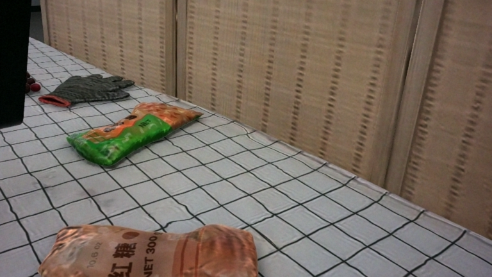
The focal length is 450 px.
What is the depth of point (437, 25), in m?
0.614
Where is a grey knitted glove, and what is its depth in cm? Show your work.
Location: (93, 83)
Opposite edges: (48, 94), (134, 82)
Apparent size = sqrt((134 - 48)^2 + (94 - 82)^2) = 87 px
Real size ≈ 15.8 cm
Depth = focal length * real size / apparent size = 450 * 15.8 / 87 = 81.7 cm
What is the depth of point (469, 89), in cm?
62.6
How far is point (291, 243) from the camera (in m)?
0.441
